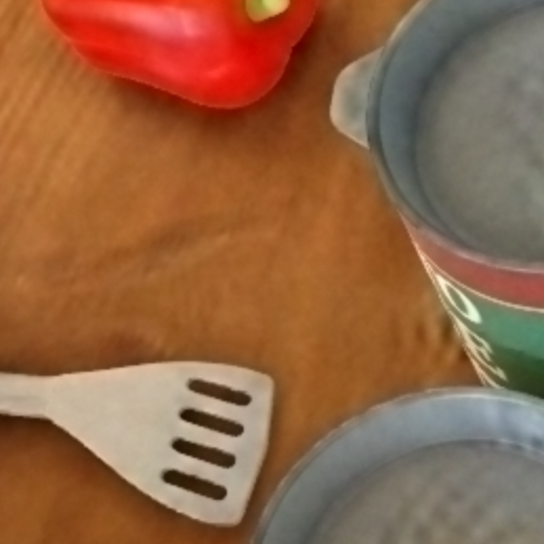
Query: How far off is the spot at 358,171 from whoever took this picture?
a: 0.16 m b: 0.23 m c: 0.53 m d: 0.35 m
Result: d
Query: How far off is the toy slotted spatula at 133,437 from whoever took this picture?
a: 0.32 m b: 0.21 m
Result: a
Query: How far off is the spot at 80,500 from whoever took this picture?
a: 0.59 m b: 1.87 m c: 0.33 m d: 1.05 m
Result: c
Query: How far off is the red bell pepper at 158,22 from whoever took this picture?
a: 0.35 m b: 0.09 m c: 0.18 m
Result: a
